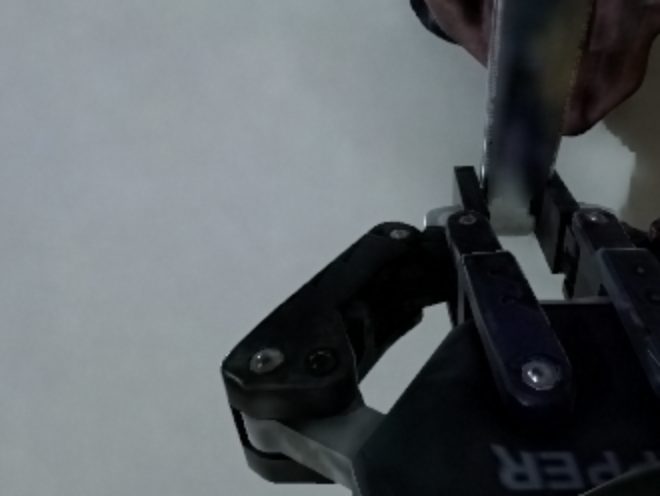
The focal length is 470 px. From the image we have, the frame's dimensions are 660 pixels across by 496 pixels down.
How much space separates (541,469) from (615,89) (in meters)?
0.107

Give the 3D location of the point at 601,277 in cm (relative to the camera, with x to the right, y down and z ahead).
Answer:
(6.0, 0.6, 9.5)

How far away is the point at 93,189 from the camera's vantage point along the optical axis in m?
0.241

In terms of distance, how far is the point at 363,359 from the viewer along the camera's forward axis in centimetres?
11.3

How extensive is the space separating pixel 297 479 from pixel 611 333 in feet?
0.216

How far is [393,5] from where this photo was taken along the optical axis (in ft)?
0.573

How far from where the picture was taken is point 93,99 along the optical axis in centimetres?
21.9

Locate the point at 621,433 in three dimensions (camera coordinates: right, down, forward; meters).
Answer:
(0.045, 0.028, 0.067)

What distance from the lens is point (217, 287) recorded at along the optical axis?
257mm

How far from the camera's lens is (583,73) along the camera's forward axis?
0.391 feet

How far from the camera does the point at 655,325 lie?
0.075m

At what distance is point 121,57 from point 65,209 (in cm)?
8.0

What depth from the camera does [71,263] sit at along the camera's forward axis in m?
0.265

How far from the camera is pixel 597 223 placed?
112 millimetres

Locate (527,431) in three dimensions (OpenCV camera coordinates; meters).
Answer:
(0.031, 0.028, 0.070)

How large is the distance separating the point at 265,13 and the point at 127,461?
0.923 ft
